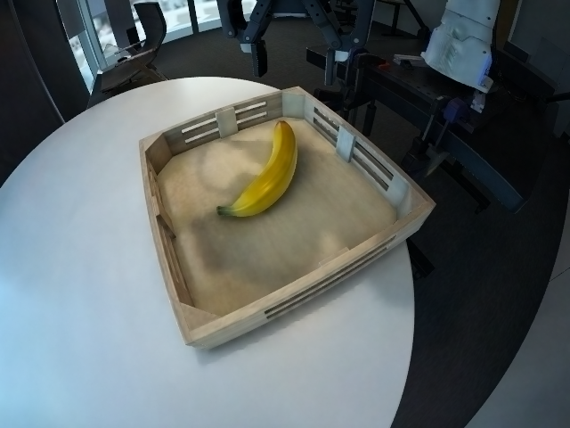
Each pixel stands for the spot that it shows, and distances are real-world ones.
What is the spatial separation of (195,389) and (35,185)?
0.57 meters

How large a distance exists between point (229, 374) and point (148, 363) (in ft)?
0.29

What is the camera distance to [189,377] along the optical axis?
0.624ft

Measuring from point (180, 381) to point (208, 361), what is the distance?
1.48 inches

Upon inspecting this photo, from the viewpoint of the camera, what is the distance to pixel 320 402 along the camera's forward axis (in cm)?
17.8

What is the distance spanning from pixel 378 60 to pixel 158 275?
1.768 ft

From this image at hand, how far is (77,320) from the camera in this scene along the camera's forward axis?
21.1 cm

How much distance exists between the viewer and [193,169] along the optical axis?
13.53 inches

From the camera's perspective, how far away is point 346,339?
0.21 m

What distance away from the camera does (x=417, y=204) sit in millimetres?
239

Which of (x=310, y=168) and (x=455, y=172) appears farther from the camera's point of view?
(x=455, y=172)

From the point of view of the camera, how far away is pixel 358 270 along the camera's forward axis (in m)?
0.25

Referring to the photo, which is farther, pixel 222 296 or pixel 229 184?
pixel 229 184

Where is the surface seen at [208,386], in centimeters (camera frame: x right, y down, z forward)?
(-7.2, 16.3, 18.6)

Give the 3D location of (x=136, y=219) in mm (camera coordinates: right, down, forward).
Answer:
(-204, 8, 299)

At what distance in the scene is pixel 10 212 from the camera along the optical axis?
1.035ft

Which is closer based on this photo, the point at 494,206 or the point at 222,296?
the point at 222,296
